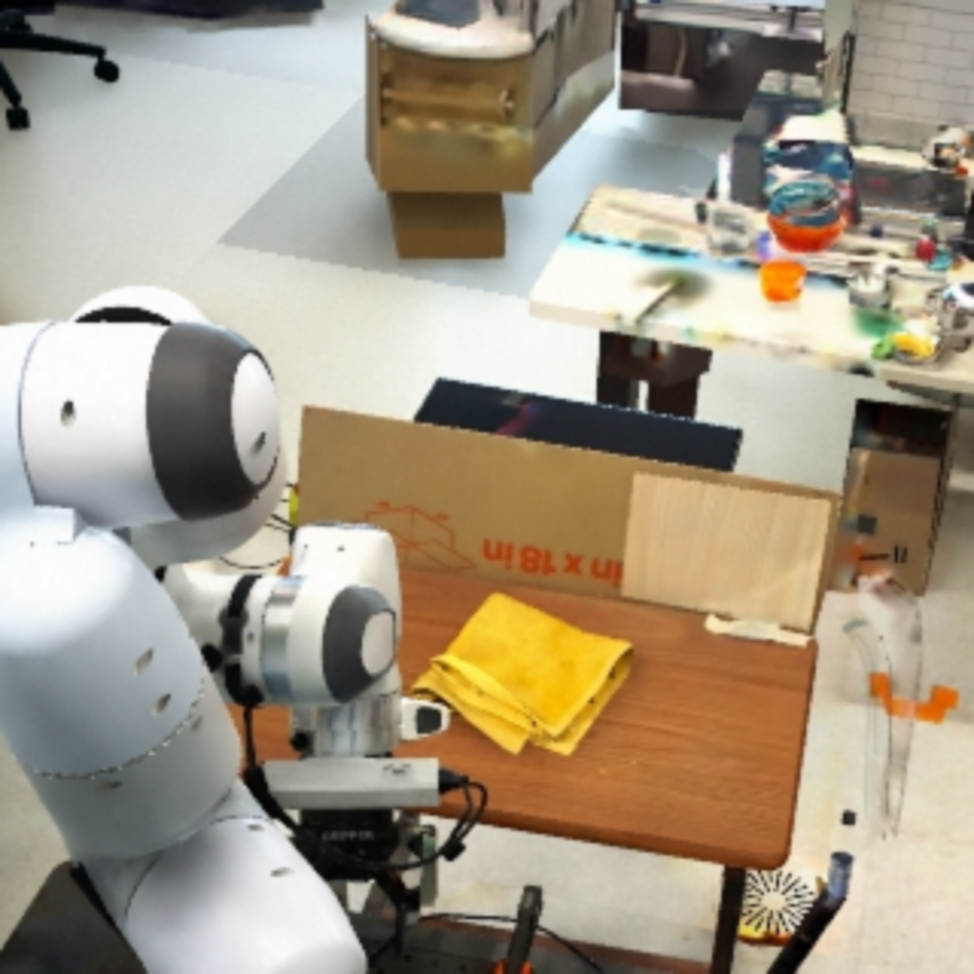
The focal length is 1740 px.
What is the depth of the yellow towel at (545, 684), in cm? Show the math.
Real size ≈ 17.1 cm
Endpoints: (457, 637), (599, 713)
Size in the image = √((599 - 457)² + (713 - 637)²) = 161 px
Depth = focal length × real size / size in the image = 1740 × 17.1 / 161 = 184.8 cm
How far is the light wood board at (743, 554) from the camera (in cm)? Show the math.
Real size ≈ 21.5 cm
Endpoints: (627, 538), (821, 566)
Size in the image = √((821 - 627)² + (566 - 538)²) = 196 px
Depth = focal length × real size / size in the image = 1740 × 21.5 / 196 = 190.9 cm
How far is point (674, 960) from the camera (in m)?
2.38
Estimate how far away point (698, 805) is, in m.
1.67
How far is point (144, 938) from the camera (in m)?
1.03
